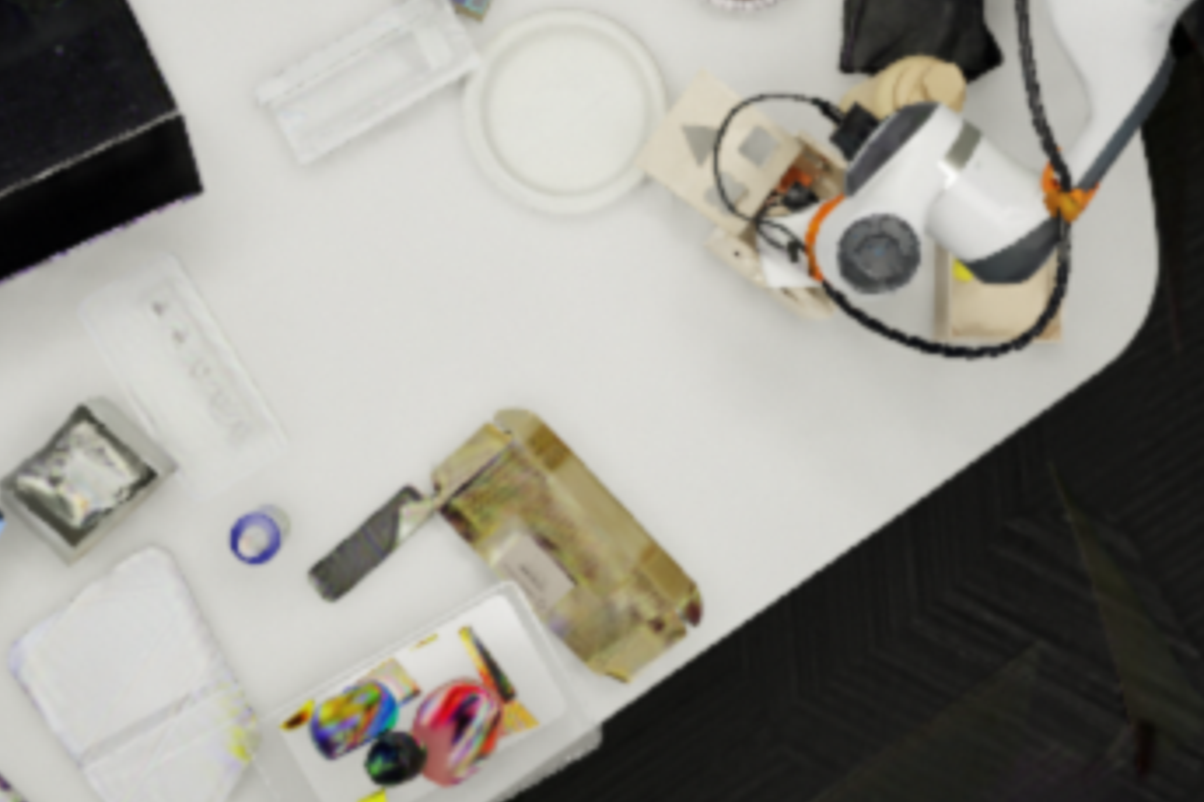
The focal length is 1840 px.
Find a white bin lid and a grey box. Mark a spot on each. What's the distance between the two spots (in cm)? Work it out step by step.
White bin lid: at (117, 716), depth ≈ 196.6 cm
Grey box: at (57, 481), depth ≈ 182.4 cm
Difference in the image plane ≈ 25.8 cm
Depth difference = 196.6 − 182.4 = 14.2 cm
Total distance = √(difference in the image plane² + depth difference²) = √(25.8² + 14.2²) = 29.4 cm
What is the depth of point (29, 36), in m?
1.939
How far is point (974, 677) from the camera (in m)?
2.815
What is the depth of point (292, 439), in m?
1.986
